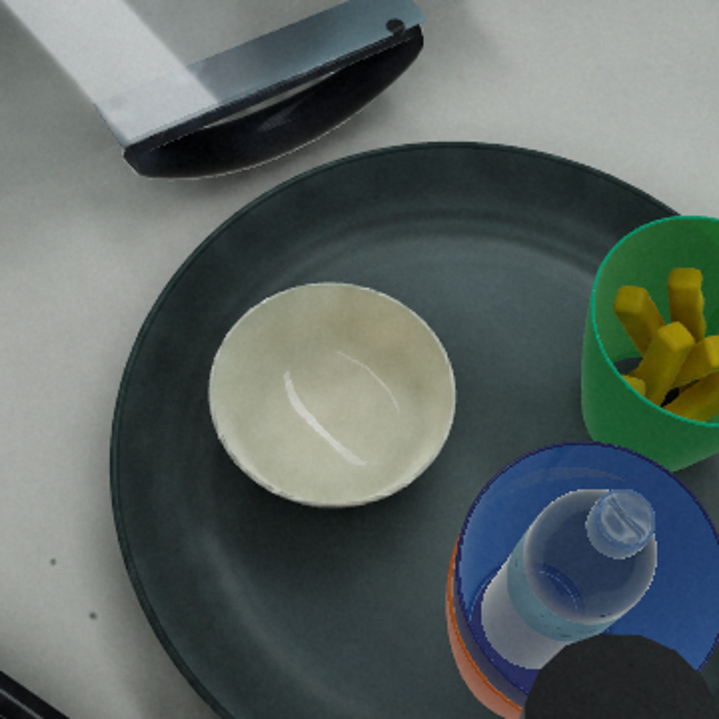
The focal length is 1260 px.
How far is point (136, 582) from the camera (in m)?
0.392
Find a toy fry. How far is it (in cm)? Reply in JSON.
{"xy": [638, 318], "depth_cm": 43.8}
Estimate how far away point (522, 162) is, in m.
0.490
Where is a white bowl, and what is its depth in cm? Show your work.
Position in the image: (364, 374)
Endpoints: (209, 396), (455, 396)
Span in pixels = 455 - 209 = 246 px
Actual span ≈ 8.2 cm
Distance from the camera = focal length · actual span / span in pixels = 1260 · 8.2 / 246 = 42.0 cm
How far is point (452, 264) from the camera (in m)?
0.493
